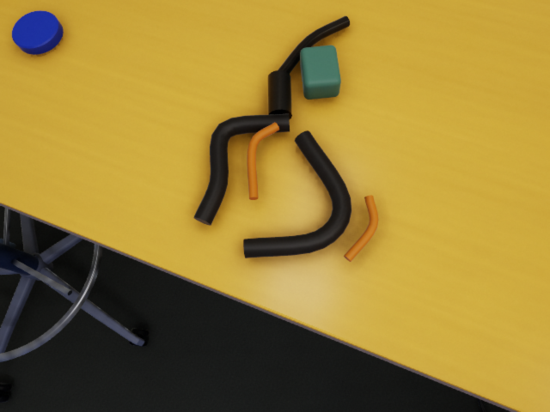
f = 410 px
[INFO] shallower of the surface at (29, 85) and the stool near (28, 269): the surface at (29, 85)
[INFO] the surface at (341, 13) vs the bent black tube near (266, 124) nearer: the bent black tube near (266, 124)
[INFO] real distance the surface at (530, 118) to the bent black tube near (266, 124): 18.3 cm
[INFO] the surface at (530, 118) depth estimate: 28.7 cm
[INFO] the surface at (513, 215) range from camera: 26.5 cm
